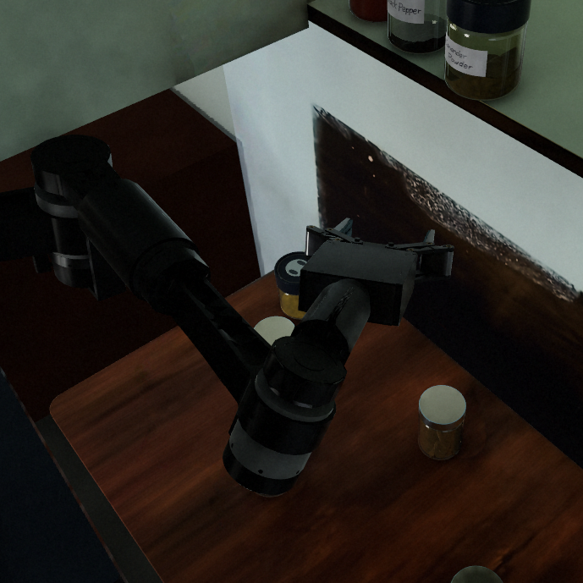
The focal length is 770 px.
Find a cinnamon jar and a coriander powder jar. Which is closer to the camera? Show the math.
Cinnamon jar: pixel (430, 439), depth ≈ 125.2 cm
Coriander powder jar: pixel (488, 58), depth ≈ 76.5 cm
Depths: 76.5 < 125.2
Closer to the camera: coriander powder jar
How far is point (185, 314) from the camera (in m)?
0.615
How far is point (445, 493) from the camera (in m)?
1.251
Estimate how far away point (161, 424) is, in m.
1.348
